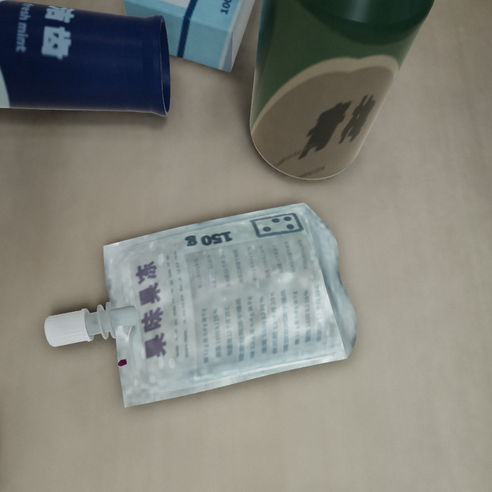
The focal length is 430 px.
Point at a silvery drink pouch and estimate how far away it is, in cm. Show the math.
Pixel: (219, 298)
Opposite edges: (88, 332), (339, 275)
Apparent size = sqrt((339 - 88)^2 + (332 - 275)^2) = 257 px
Actual size: about 12.3 cm
Distance from the camera = focal length * actual size / apparent size = 430 * 12.3 / 257 = 20.6 cm
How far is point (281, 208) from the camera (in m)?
0.225
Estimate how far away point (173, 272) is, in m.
0.196
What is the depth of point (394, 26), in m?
0.152
